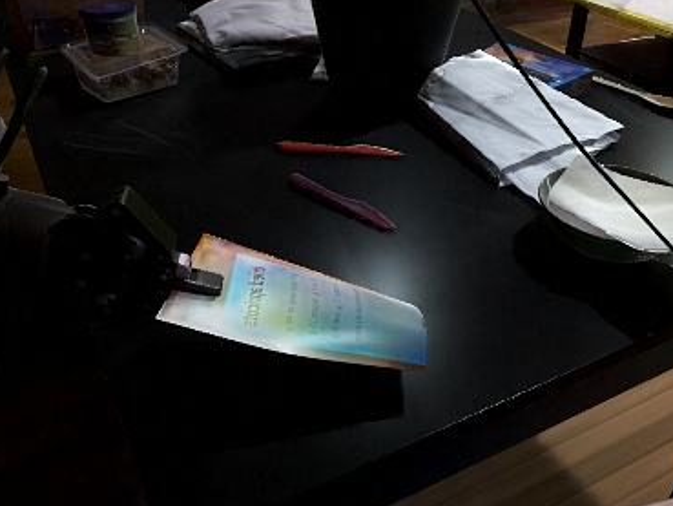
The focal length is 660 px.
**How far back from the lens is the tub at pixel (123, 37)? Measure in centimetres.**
105.0

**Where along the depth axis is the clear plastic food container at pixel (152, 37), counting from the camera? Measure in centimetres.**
113.3

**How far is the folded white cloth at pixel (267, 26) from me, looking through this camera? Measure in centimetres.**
121.7

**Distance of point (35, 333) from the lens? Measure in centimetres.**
175.2

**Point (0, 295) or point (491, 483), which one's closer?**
point (491, 483)

